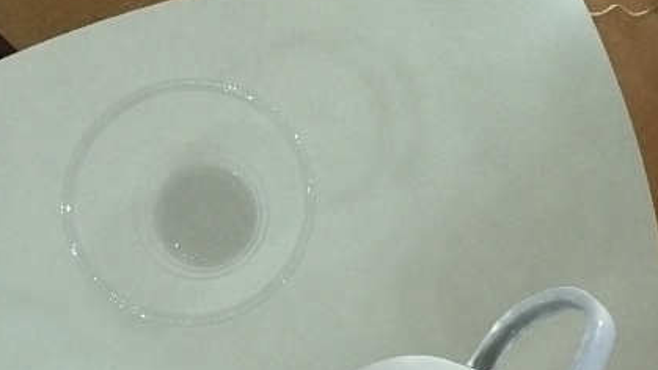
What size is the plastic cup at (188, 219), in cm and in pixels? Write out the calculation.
Real size ≈ 9.5 cm
Edges: (188, 78), (188, 326)
Size in pixels = 326 - 78 = 248 px
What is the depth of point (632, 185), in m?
0.26
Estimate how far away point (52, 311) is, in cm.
23.8
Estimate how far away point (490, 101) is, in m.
0.26
